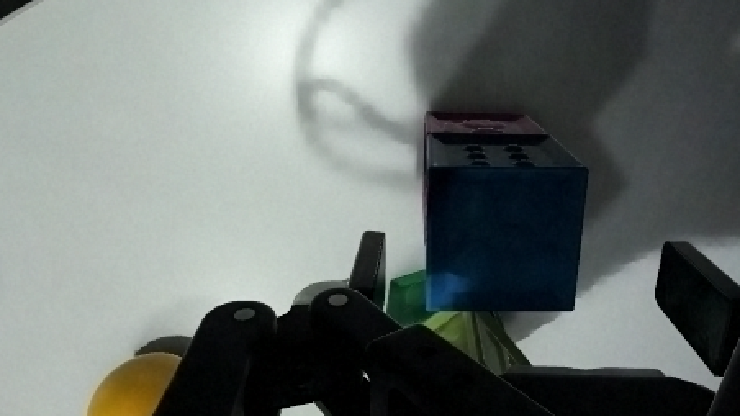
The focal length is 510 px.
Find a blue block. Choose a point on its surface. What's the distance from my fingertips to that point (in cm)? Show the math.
Where the fingertips would meet: at (516, 245), depth ≈ 17.1 cm
Blue block: at (518, 203), depth ≈ 17.3 cm
Forward = object depth - fingertip depth = 17.3 - 17.1 = 0.2 cm
Right of the fingertips ≈ 0.1 cm
Down from the fingertips ≈ -1.4 cm
Distance = √(forward² + right² + down²) = √(0.2² + 0.1² + (-1.4)²) = 1.4 cm
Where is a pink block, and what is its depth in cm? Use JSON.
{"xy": [475, 123], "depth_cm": 24.7}
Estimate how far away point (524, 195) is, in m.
0.172
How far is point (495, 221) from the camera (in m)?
0.175
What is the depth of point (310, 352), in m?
0.106
